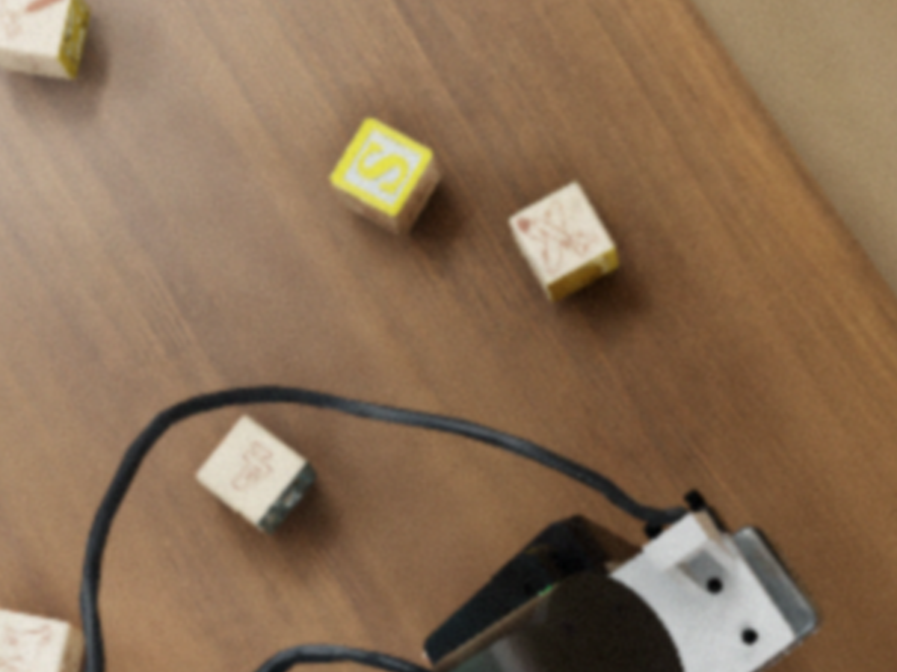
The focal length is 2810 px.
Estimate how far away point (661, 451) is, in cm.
107.6
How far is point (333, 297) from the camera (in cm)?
109.2
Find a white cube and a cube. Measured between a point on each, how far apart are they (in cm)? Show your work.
White cube: at (10, 658), depth ≈ 103.5 cm
Cube: at (404, 179), depth ≈ 106.9 cm
Difference across the image ≈ 22.8 cm
Depth difference = 106.9 − 103.5 = 3.4 cm
Total distance = √(difference across the image² + depth difference²) = √(22.8² + 3.4²) = 23.1 cm
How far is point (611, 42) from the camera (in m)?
1.111
